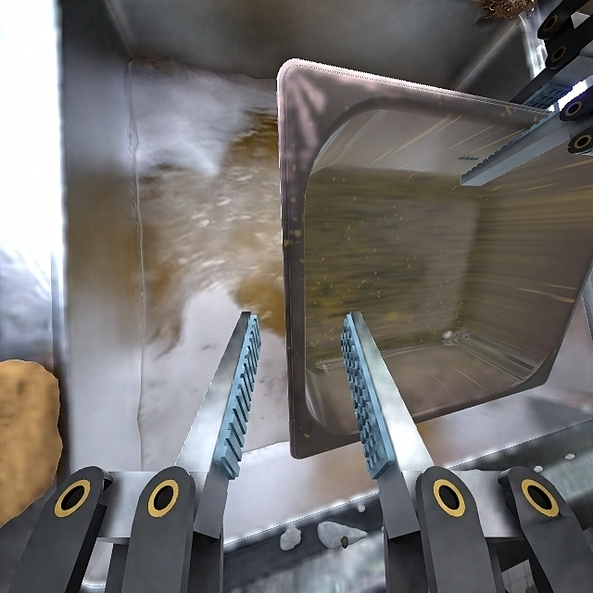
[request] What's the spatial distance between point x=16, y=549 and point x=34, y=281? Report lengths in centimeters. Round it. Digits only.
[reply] 16
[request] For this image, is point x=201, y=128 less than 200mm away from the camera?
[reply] no
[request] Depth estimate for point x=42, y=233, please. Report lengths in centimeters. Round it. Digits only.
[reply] 14
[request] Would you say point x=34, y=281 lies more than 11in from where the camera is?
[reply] no
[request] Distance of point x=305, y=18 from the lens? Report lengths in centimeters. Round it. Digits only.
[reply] 25
